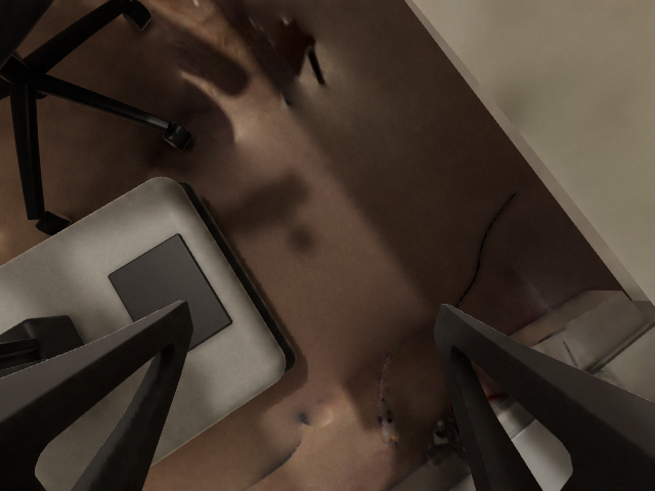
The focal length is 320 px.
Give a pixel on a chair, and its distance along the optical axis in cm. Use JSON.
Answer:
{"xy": [20, 18], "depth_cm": 46.9}

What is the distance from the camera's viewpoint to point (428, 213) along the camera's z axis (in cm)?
82.1

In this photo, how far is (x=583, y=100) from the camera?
8.2 centimetres

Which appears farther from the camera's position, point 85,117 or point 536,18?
point 85,117

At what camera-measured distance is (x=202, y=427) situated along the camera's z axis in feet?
1.884

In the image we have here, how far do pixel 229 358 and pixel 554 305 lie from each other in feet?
2.546

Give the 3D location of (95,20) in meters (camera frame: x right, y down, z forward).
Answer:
(-0.542, -0.526, 0.749)

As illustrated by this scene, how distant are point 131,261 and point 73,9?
79.5cm

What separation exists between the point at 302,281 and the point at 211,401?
1.062 feet

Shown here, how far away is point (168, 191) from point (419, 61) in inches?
28.81

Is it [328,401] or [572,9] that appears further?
[328,401]

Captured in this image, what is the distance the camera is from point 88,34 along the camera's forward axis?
0.749 metres

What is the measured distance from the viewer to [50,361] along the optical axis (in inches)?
2.62

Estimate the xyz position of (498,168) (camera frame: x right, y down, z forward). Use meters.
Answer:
(0.451, -0.203, 0.842)

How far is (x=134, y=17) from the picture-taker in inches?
32.27

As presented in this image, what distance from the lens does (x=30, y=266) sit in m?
0.591

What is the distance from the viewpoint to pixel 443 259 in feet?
2.646

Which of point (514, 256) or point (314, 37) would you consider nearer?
point (514, 256)
